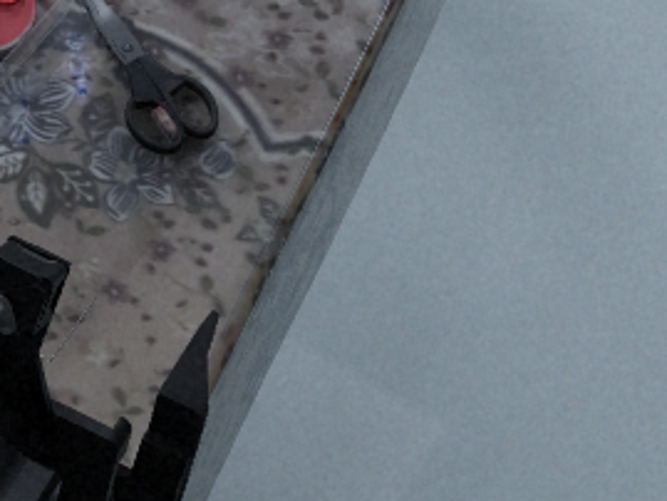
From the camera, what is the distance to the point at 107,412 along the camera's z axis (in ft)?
4.03

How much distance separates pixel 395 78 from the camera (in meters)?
1.42

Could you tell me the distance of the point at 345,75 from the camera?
1303 mm

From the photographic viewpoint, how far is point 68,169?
127.4cm

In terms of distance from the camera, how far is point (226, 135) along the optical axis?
4.220 ft

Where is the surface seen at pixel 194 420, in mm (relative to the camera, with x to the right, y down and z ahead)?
(-53, 64, 1033)

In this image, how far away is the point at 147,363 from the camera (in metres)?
1.24

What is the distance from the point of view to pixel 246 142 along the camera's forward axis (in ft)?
4.22

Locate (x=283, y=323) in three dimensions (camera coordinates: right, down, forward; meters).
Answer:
(-0.025, 0.037, 1.390)

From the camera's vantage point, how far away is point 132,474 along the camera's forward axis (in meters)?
1.06
